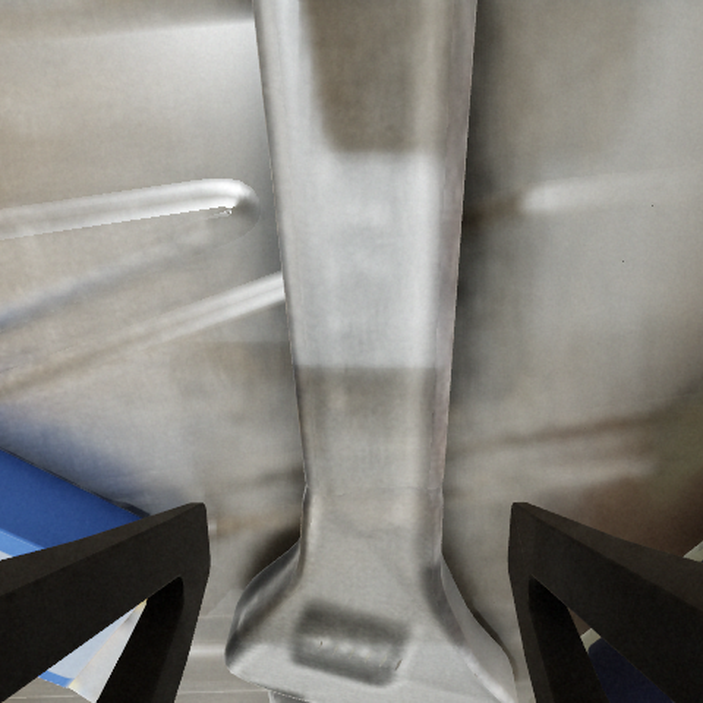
For the arm to point straight at pixel (305, 680), its up/down shift in the gripper's own frame is 5.3 cm down.
According to the wrist camera, pixel (602, 251) sits relative to the claw's center line at 5.2 cm up.
The off-center distance of pixel (602, 251) from the gripper centerline is 4.4 cm to the right.
The gap between the jaw tips and pixel (486, 649) is about 6.6 cm.
Seen from the wrist camera, pixel (305, 680) is offset from the fingertips by 1.4 cm to the left.
